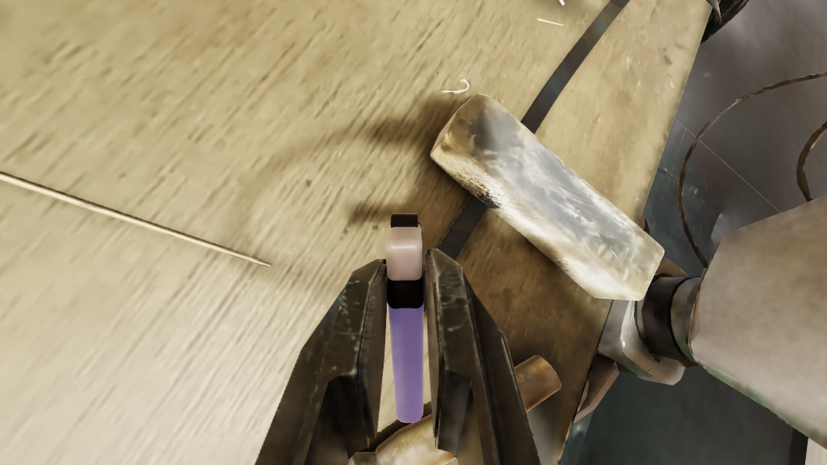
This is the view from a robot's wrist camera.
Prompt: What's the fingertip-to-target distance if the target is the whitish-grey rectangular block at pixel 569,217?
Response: 6 in.

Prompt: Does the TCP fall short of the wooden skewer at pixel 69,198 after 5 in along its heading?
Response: No.

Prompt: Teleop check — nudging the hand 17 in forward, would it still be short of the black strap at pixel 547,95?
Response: No.

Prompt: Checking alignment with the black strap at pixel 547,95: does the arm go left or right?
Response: Right.

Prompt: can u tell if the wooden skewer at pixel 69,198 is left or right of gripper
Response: Left.

